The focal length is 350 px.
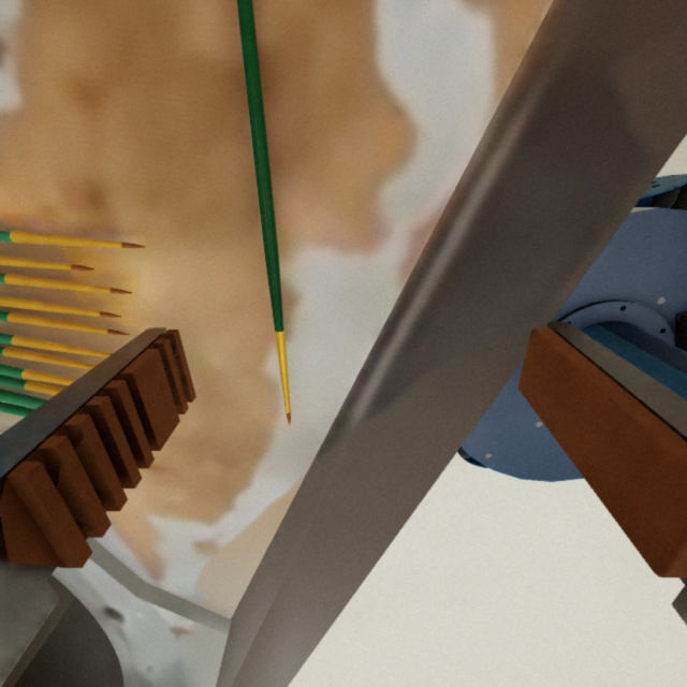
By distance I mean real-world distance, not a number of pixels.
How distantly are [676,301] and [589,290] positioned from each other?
148 mm

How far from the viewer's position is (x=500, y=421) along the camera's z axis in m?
0.677

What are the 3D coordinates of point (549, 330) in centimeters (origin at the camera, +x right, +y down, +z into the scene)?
(3.8, -0.3, 6.6)

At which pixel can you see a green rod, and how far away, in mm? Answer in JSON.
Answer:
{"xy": [265, 186], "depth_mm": 96}

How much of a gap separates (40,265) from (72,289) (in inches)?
0.40

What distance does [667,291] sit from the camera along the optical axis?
1.889ft

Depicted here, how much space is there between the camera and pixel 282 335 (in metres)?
0.113

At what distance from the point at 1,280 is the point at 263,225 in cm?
8.4

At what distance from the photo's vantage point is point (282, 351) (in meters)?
0.115

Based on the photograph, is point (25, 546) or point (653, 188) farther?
point (653, 188)

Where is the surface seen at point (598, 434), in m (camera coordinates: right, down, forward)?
(0.036, 0.013, 0.049)

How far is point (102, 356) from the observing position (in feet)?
0.382

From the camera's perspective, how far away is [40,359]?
117 mm

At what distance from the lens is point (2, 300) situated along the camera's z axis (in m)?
0.109

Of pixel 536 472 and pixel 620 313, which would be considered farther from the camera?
pixel 536 472

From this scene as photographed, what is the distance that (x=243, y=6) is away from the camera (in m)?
0.082

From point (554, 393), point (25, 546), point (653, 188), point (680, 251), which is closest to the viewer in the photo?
point (25, 546)
